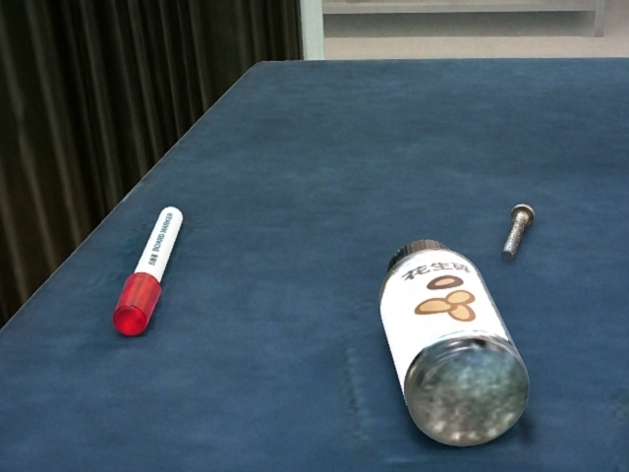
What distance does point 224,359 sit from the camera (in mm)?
587

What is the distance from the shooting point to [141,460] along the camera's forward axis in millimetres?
513

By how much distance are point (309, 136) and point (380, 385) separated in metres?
0.361

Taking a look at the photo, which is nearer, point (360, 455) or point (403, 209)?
point (360, 455)

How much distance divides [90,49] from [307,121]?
0.995 feet

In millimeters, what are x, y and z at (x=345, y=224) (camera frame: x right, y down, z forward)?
(20, -7, 725)

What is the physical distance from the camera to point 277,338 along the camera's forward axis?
602 mm

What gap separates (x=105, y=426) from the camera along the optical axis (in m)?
0.540

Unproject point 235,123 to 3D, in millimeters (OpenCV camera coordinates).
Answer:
(-66, -93, 916)

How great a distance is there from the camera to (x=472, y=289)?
52.8 cm

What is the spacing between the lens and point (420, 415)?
49.1 centimetres

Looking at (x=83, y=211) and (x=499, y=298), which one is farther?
(x=83, y=211)

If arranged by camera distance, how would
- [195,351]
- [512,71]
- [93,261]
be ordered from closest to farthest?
[195,351] → [93,261] → [512,71]

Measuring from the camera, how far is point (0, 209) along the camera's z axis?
1031 millimetres

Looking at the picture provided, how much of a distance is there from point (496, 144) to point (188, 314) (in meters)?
0.312

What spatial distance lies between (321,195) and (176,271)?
136mm

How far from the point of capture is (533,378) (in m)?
0.549
